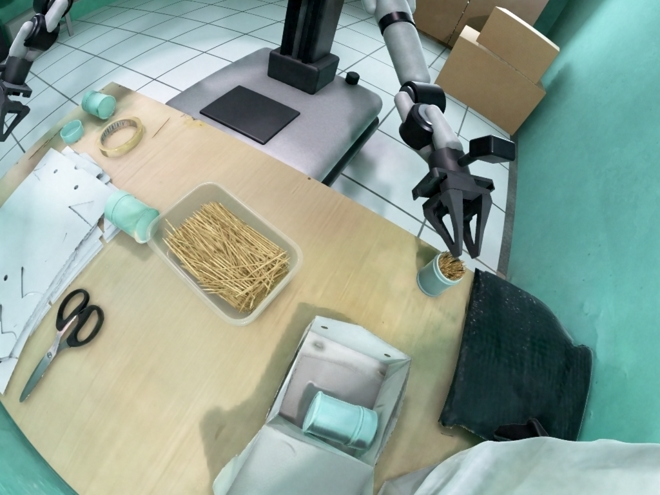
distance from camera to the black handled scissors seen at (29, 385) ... 21.0 cm
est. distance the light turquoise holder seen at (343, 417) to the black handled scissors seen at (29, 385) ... 40.5 cm
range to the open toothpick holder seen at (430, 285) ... 39.1 cm
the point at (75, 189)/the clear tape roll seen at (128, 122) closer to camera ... the point at (75, 189)
